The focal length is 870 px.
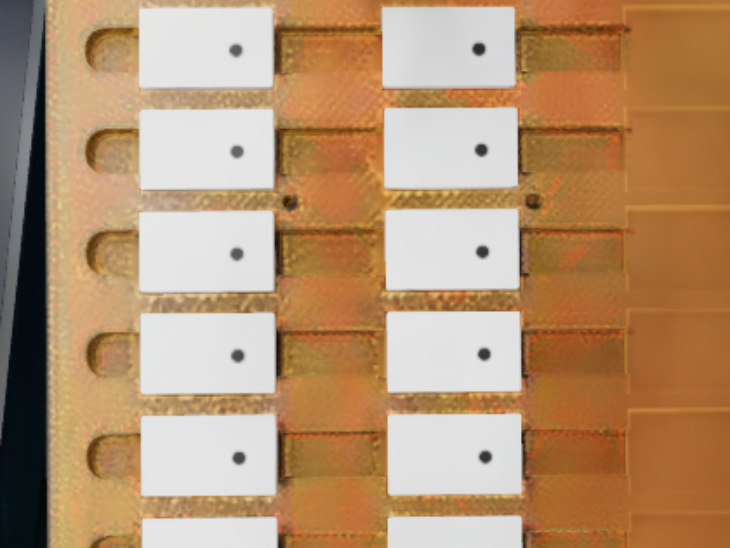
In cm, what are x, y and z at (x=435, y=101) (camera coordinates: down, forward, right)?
(-4.4, 24.1, 2.0)

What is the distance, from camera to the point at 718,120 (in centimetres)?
23.2

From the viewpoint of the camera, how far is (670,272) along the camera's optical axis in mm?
226

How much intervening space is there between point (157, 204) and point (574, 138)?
0.369ft

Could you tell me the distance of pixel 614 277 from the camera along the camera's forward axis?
227mm

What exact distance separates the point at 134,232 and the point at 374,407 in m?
0.079

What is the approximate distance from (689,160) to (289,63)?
0.363 ft

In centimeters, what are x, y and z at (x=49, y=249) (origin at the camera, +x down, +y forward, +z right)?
(-0.4, 24.6, -8.1)

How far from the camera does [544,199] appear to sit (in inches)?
9.16

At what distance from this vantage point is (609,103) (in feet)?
0.773

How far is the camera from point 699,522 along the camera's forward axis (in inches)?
8.36

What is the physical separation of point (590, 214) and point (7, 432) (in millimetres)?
213

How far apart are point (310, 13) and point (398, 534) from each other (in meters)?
0.140

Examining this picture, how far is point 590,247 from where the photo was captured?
233 mm

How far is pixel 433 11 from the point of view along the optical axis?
0.244 m

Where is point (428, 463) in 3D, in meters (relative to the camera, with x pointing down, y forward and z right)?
(0.050, 0.222, 0.017)

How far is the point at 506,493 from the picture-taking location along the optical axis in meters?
0.218
